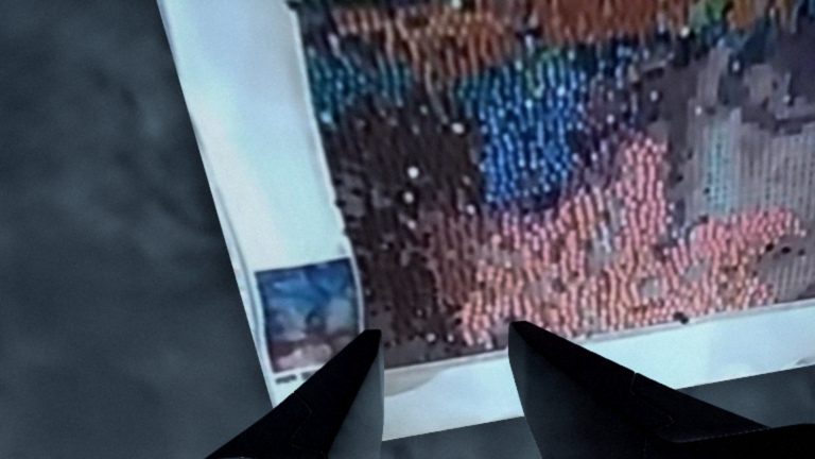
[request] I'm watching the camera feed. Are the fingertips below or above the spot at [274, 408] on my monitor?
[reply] above
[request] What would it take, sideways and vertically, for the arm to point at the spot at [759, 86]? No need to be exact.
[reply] 4 inches to the right, 2 inches up
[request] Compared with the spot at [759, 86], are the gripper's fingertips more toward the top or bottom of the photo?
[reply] bottom
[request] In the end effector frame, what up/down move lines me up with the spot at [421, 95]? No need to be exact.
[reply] 2 inches up
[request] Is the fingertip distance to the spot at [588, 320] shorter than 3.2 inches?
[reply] yes
